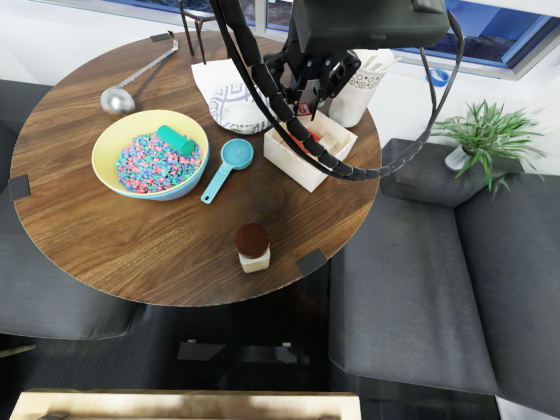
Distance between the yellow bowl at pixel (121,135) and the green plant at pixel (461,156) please About 53.9 in.
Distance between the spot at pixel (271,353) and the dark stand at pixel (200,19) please About 52.5 in.
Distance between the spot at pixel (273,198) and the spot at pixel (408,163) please About 41.1 in.
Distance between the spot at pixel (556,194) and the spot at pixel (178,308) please About 75.0 in.
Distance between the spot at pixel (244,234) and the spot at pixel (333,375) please About 51.3 in.
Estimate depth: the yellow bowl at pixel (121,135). About 14.5 in.
